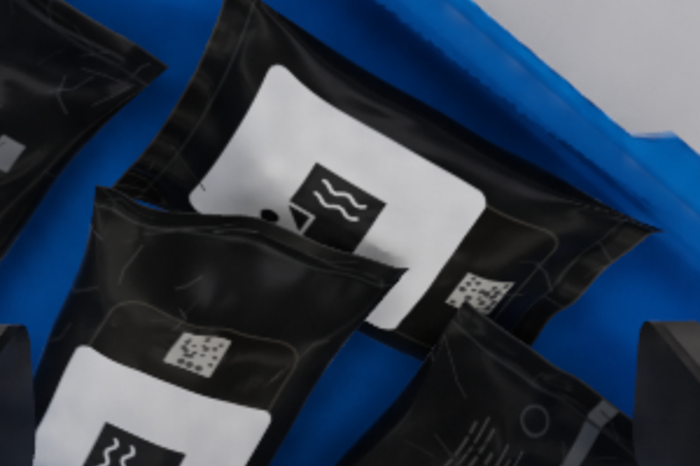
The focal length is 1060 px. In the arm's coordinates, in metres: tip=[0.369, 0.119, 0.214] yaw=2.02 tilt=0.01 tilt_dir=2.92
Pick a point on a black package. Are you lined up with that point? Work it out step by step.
Black package: at (204, 420)
Spot straight below the gripper: (321, 162)
Gap right in the image ≈ -0.033 m
Gap up in the image ≈ -0.073 m
Image right, in the arm's axes = (cos(yaw), sin(yaw)) = (cos(2.02), sin(2.02)) = (-0.434, 0.901)
Image up, in the arm's axes = (-sin(yaw), cos(yaw)) = (-0.901, -0.434)
Move = gap right × image right + gap up × image up = -0.033 × (-0.434, 0.901) + (-0.073) × (-0.901, -0.434) = (0.080, 0.002) m
New position = tip + move = (0.369, 0.119) + (0.080, 0.002) = (0.449, 0.121) m
Length of the move = √(0.080² + 0.002²) = 0.080 m
Lined up (within 0.02 m)? 0.080 ≥ 0.02, so no
